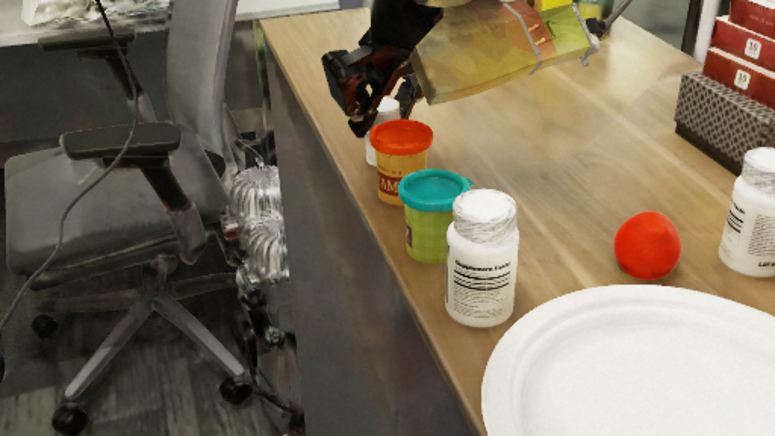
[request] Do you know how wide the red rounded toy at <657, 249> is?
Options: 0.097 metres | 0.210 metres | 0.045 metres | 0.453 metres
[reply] 0.045 metres
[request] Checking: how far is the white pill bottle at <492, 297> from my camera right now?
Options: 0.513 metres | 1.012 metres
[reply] 0.513 metres
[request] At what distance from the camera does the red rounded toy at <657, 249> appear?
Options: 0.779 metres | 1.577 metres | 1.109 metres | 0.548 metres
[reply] 0.548 metres
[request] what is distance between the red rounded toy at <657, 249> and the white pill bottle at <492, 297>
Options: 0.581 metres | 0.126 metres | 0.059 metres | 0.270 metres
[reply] 0.126 metres
